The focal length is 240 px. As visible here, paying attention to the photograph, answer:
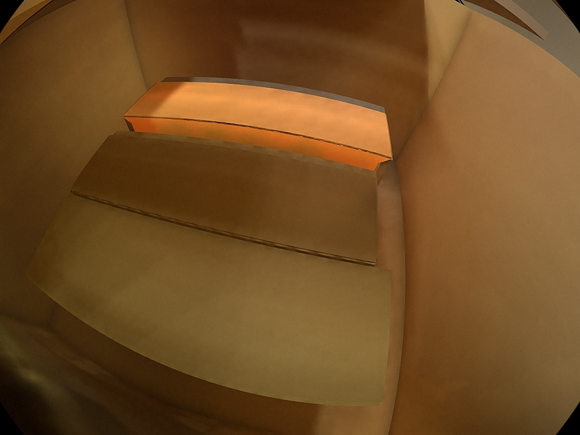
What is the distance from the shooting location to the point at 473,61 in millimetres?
117

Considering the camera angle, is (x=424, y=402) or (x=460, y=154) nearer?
(x=424, y=402)

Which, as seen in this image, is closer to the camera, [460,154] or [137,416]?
[137,416]

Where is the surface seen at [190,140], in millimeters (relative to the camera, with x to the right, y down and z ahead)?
(-57, -44, 121)

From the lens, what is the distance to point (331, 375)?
67mm

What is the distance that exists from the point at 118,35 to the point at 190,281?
273mm

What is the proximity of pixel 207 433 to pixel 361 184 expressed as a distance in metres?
0.18

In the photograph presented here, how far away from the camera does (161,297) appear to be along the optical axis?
0.247 feet

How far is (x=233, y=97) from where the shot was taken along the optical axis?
0.13 metres

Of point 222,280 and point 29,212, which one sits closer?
point 222,280

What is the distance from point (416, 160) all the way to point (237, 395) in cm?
27.1

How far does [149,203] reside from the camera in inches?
3.72

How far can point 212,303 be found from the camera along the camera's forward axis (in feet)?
0.25

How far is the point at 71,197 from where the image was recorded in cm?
9.4

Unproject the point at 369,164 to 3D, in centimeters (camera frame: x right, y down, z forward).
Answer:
(4.5, -3.0, 12.6)

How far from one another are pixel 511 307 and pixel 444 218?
93 millimetres

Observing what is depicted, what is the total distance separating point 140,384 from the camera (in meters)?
0.13
